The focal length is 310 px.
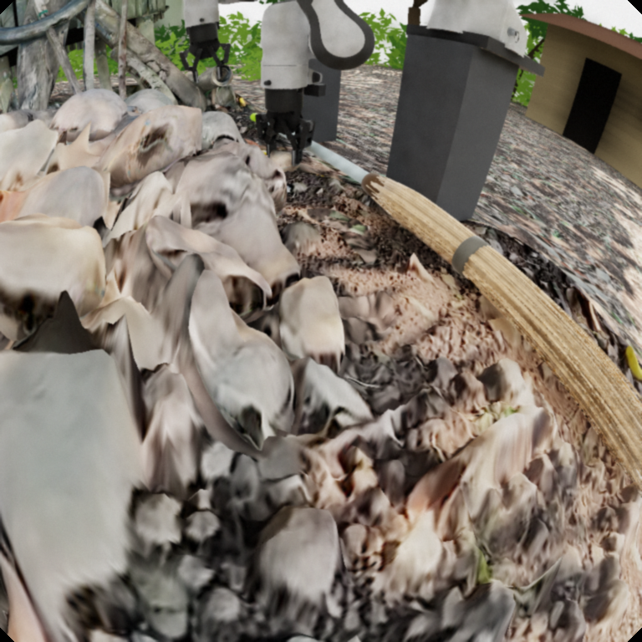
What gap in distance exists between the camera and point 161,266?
0.198 metres

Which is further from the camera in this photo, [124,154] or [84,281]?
[124,154]

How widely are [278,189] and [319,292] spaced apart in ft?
0.728

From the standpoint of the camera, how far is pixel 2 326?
0.110 meters

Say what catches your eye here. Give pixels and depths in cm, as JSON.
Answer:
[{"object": "grey stick", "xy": [87, 77], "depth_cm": 52.1}, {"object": "broom", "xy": [483, 268], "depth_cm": 31.2}, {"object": "grey stone", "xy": [217, 333], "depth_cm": 18.9}]

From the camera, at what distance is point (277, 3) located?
1.004 ft

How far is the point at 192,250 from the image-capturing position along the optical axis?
20.8 centimetres

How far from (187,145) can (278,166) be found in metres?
0.138

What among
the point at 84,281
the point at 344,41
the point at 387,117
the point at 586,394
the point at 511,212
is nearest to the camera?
the point at 84,281

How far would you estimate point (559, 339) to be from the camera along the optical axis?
0.775ft

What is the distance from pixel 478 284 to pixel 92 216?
436 millimetres

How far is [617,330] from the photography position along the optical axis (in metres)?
0.415

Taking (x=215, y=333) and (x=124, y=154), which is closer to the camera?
(x=215, y=333)

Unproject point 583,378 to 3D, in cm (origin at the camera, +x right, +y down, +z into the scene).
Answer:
(25.2, 5.5, 21.5)

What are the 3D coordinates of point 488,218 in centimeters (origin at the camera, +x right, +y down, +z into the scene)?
(51.8, -31.7, 81.2)

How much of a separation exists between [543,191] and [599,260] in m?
0.692

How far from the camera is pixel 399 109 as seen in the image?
0.447m

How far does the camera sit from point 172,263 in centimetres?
19.3
